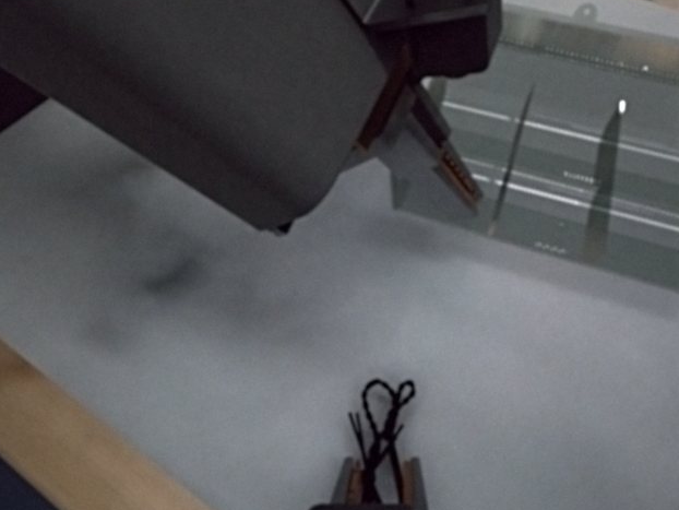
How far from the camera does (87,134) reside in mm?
291

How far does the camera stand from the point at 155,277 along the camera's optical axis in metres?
0.222

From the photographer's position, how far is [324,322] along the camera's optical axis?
186mm

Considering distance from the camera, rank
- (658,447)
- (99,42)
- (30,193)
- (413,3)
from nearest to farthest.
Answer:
(99,42) < (413,3) < (658,447) < (30,193)

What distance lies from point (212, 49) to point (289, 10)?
25mm

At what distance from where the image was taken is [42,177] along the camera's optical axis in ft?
0.911

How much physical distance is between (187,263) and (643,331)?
0.894ft

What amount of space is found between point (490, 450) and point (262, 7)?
7.32 inches

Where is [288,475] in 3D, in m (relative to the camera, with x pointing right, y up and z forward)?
(-0.021, -0.111, 0.154)

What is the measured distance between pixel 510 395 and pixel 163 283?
0.211m

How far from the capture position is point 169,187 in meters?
0.254

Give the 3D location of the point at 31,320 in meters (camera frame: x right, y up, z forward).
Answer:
(-0.168, -0.044, 0.224)

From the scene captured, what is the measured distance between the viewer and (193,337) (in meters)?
0.198

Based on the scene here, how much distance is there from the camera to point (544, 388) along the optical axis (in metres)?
0.144

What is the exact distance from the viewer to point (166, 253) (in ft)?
0.751

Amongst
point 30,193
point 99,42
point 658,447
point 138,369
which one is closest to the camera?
point 99,42

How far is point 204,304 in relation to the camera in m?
0.207

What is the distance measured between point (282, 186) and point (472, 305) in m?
0.134

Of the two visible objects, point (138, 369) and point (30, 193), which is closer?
point (138, 369)

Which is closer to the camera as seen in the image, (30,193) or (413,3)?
(413,3)

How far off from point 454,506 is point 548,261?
144 millimetres

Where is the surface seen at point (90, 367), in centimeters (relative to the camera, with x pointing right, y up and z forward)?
(-12.8, -6.7, 20.2)

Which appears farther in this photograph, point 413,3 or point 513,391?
point 513,391
